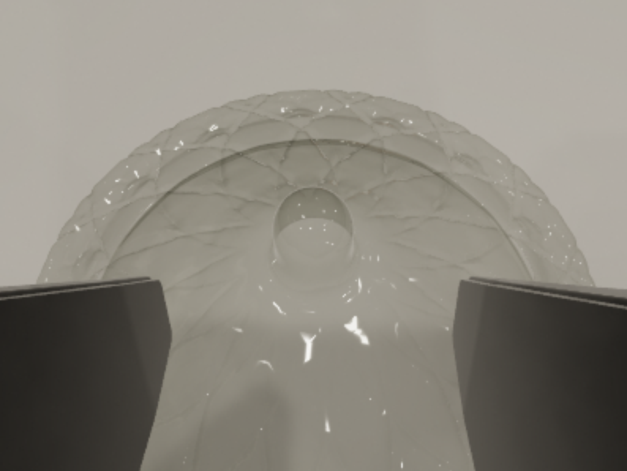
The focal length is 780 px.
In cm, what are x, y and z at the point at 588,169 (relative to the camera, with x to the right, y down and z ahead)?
(7.0, -1.7, 19.7)

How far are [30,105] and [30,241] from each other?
4.1 centimetres

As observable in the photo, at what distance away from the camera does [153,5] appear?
22.4 centimetres

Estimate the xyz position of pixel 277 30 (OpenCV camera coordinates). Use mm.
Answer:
(-10, -57, 220)

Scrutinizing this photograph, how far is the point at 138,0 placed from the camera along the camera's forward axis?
0.225 m

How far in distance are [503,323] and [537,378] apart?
0.012m

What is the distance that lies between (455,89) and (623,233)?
58mm

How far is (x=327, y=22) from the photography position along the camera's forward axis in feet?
0.724

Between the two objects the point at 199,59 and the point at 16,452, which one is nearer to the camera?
the point at 16,452

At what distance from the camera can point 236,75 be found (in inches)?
8.37

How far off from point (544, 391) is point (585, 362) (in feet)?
0.036

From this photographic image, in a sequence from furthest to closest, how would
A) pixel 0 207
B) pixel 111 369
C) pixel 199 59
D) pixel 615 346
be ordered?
pixel 199 59 → pixel 0 207 → pixel 111 369 → pixel 615 346

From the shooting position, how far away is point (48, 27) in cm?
22.1

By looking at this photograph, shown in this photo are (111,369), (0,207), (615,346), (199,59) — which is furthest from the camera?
(199,59)

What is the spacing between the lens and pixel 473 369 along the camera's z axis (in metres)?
0.094

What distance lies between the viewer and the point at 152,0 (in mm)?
225

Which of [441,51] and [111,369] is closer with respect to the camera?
[111,369]

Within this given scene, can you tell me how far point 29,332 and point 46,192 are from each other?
5.53 inches

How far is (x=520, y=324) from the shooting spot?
0.072 metres

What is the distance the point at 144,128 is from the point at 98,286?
13.0 centimetres

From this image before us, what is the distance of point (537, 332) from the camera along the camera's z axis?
0.067 m

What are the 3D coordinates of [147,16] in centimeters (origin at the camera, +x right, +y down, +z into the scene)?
(-4.7, -6.1, 22.3)

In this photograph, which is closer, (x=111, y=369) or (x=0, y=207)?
(x=111, y=369)
